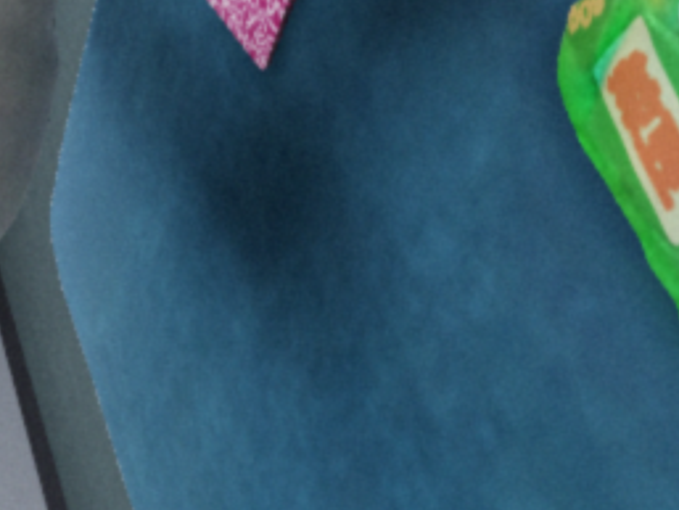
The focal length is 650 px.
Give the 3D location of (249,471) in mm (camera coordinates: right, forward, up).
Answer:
(-44, 404, -127)

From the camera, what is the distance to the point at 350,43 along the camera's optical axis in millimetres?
304

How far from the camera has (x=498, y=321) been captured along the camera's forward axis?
23.7 centimetres

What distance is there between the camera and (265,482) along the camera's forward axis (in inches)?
15.34

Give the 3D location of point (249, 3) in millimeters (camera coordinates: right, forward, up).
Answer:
(-42, 368, 138)

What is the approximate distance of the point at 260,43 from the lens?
0.361m

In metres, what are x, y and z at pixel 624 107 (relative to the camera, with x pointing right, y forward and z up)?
(0.081, 0.167, 0.042)

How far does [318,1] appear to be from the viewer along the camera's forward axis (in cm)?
32.3

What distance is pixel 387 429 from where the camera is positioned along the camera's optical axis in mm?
296

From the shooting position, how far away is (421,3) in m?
0.263

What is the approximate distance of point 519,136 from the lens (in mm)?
224

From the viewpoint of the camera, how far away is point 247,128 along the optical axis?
38.7 cm
